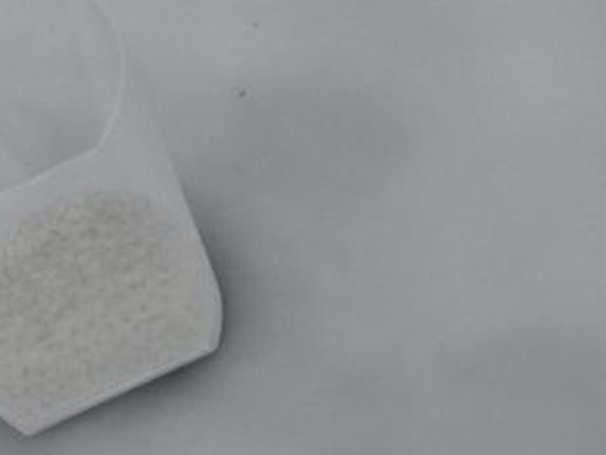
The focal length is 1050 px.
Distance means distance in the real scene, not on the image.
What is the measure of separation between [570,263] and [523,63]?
0.057 metres

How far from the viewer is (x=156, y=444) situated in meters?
0.223

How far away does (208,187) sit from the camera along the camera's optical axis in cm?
25.9

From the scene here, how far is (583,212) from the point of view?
23.3 centimetres

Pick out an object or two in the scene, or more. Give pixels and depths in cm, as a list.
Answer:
- translucent plastic measuring cup [78,255]: 18.3 cm

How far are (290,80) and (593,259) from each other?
3.51 inches

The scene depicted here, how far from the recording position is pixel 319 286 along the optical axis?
236 millimetres

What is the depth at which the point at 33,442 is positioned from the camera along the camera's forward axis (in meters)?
0.229

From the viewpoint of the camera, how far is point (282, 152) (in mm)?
260

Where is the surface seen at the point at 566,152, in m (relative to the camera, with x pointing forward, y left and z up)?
(0.243, -0.057, 0.017)

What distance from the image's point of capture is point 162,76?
0.934ft

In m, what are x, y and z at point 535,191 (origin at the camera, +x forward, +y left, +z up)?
(0.239, -0.049, 0.008)

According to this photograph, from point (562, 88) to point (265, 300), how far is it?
8.4 centimetres

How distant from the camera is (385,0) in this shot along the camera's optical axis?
0.282m
